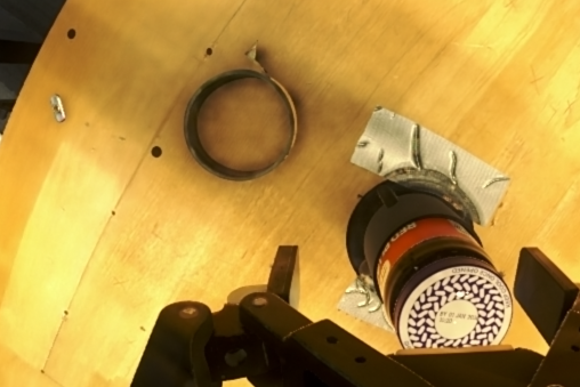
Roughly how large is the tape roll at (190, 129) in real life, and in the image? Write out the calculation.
Physical size ≈ 8.1 cm
Edges: (240, 69), (240, 181)
Apparent size = 181 − 69 = 112 px
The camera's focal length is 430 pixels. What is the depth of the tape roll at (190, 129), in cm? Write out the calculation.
Distance = focal length × physical size / apparent size = 430 × 8.1 / 112 = 31.1 cm
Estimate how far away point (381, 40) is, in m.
0.301
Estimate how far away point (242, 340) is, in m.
0.110
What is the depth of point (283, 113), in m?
0.319
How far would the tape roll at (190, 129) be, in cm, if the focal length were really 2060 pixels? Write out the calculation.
Distance = focal length × physical size / apparent size = 2060 × 8.1 / 112 = 149.0 cm
